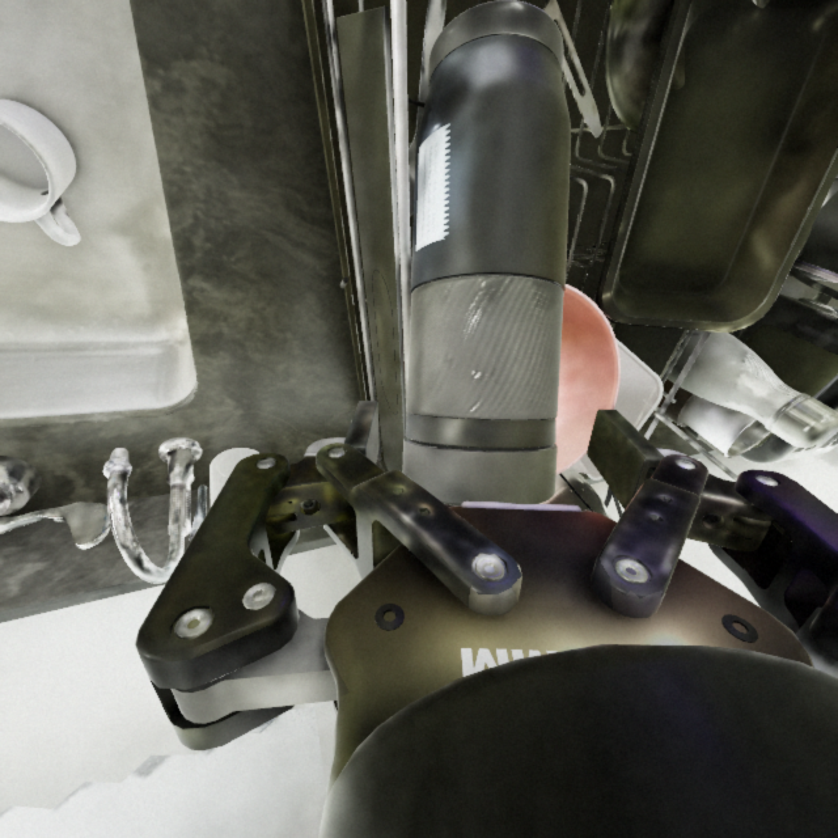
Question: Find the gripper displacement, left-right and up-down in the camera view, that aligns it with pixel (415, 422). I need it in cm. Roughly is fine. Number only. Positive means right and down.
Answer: [-3, 1]

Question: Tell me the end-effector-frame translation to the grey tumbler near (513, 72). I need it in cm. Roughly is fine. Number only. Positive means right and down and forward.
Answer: [1, -13, 5]

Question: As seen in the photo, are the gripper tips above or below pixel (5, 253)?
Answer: below

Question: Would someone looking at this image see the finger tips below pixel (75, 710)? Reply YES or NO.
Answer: NO

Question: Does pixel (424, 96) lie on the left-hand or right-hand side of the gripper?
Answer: left

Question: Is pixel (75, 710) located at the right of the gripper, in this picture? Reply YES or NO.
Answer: NO

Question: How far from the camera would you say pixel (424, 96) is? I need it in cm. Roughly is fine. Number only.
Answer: 23

